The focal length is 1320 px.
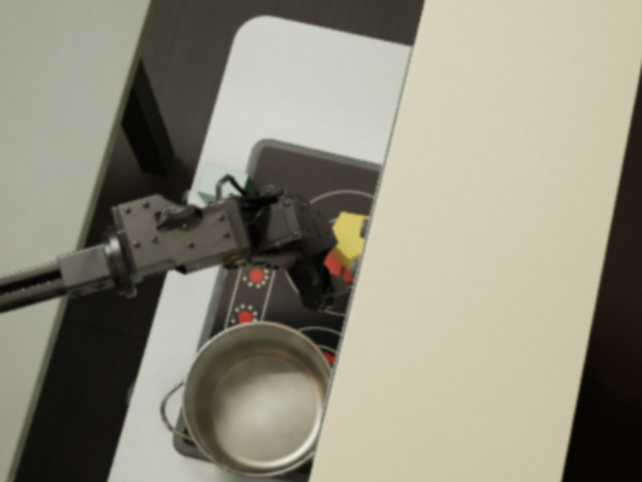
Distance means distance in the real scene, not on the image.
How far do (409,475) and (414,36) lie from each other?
1.162 meters

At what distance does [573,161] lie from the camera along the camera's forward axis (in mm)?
701

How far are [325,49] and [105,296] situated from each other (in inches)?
24.74

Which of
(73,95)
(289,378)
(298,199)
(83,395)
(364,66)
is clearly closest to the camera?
(298,199)

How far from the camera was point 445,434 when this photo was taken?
0.664 metres

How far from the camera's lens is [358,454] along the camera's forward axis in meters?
0.661

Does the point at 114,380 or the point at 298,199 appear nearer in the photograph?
the point at 298,199

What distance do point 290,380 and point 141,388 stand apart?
0.122m

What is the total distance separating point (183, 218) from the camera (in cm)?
85.6

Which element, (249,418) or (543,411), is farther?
(249,418)

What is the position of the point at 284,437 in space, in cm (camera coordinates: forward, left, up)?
(105.7, 2.9, -15.7)

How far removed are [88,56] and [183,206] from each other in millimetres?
474

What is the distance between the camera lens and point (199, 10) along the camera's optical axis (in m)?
1.764

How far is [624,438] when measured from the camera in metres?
1.604

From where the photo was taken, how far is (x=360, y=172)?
1115 mm

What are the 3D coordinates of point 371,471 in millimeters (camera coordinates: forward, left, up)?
(659, -25, -115)

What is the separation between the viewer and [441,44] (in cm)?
71.9

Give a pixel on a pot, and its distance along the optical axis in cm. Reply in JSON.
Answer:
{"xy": [283, 386], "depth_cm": 106.8}
